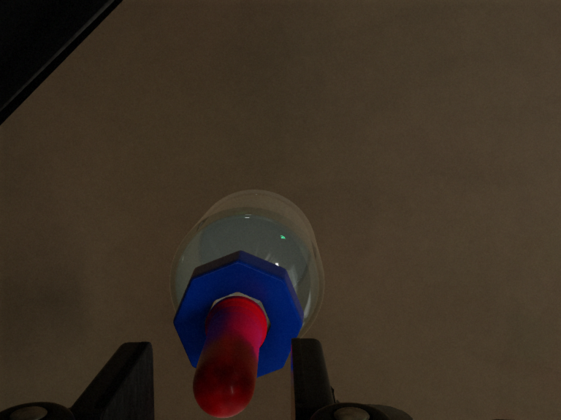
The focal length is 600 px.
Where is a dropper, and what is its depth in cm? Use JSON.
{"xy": [235, 387], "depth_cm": 12.3}
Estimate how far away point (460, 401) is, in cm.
28.1
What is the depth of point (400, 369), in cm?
28.0
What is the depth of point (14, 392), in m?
0.29
